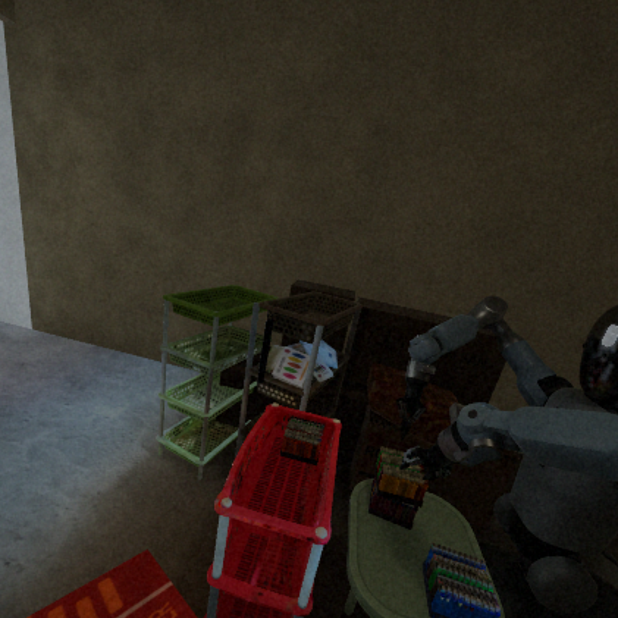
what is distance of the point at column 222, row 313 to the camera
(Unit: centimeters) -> 129.7 cm
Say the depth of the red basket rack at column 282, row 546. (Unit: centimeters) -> 95.4 cm
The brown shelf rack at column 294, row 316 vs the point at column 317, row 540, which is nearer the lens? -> The point at column 317, row 540
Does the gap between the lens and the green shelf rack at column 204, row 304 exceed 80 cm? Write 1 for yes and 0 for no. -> 1
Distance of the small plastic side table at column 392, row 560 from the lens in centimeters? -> 78.5 cm
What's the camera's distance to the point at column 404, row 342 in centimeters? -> 163.0 cm
